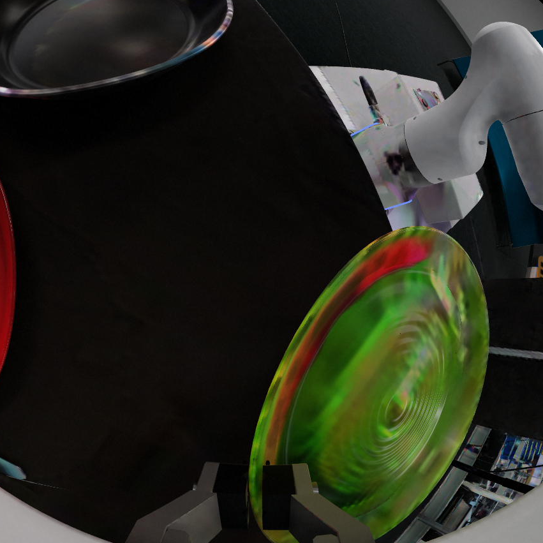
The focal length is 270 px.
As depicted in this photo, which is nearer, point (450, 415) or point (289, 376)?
point (289, 376)

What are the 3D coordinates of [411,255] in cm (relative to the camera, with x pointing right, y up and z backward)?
(6.6, 0.8, -11.8)

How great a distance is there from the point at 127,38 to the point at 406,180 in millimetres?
395

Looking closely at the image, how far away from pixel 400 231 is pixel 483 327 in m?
0.122

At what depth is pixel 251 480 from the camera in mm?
67

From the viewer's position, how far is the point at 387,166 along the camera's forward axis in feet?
1.205

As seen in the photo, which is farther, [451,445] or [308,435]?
[451,445]

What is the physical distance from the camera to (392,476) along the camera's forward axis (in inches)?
5.05

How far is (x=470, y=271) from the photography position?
133 millimetres

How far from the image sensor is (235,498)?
2.22 inches

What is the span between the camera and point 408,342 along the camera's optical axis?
0.128 metres

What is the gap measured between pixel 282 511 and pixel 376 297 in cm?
9.4

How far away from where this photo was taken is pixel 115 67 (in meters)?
0.146

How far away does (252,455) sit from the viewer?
0.068 meters

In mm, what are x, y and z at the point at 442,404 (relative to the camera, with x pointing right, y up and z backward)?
(123, -92, -150)

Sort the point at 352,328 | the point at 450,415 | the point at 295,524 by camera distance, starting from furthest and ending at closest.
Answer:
the point at 450,415 → the point at 352,328 → the point at 295,524

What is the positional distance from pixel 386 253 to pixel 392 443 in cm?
11.2
